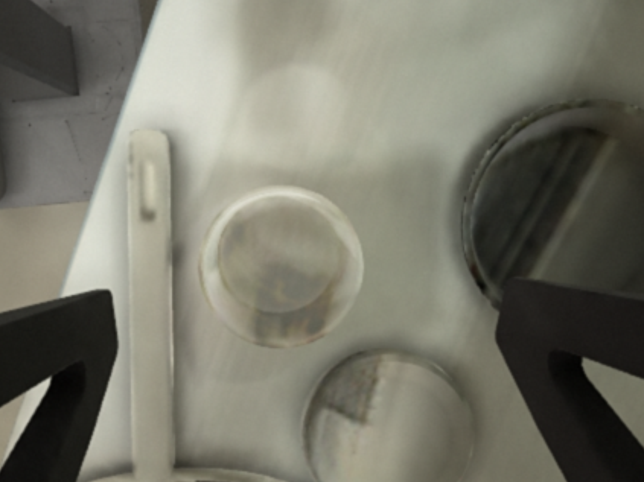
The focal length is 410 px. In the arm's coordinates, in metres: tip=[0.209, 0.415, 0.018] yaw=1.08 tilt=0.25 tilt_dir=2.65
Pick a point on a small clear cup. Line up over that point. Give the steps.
Small clear cup: pixel (293, 265)
Spot straight below the gripper: (285, 248)
Offset right in the picture: about 0.002 m
Offset up in the picture: about -0.007 m
Picture right, in the arm's axes = (cos(yaw), sin(yaw)) = (cos(1.08), sin(1.08)) = (0.471, 0.882)
Picture up, in the arm's axes = (-sin(yaw), cos(yaw)) = (-0.882, 0.471)
Move = offset right * picture right + offset up * picture up = 0.002 * (0.471, 0.882) + (-0.007) * (-0.882, 0.471) = (0.007, -0.002) m
Goal = tip + move = (0.209, 0.415) + (0.007, -0.002) = (0.216, 0.413) m
Distance to move = sqrt(0.007^2 + (-0.002)^2) = 0.007 m
Lined up already (within 0.02 m)? 0.007 < 0.02, so yes
